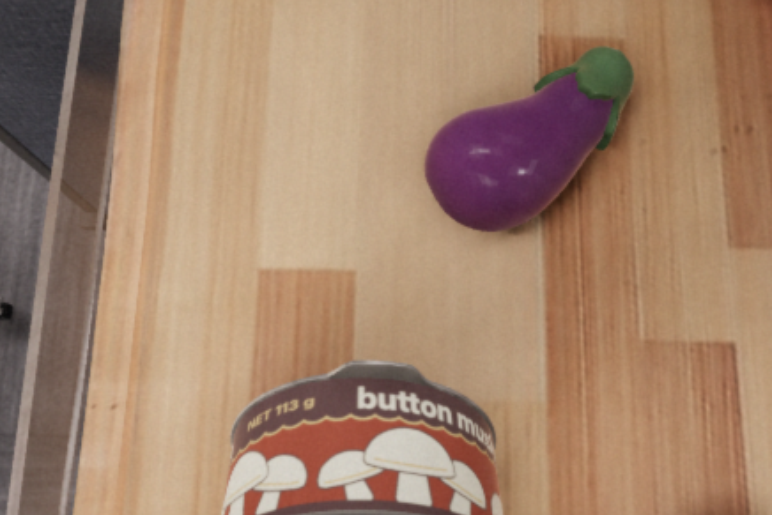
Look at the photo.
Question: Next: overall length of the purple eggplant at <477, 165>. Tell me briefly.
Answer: Roughly 7.1 cm.

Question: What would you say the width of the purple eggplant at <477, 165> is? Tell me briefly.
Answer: About 3.3 cm across.

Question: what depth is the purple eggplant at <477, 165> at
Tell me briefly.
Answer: Maybe 19.5 cm.

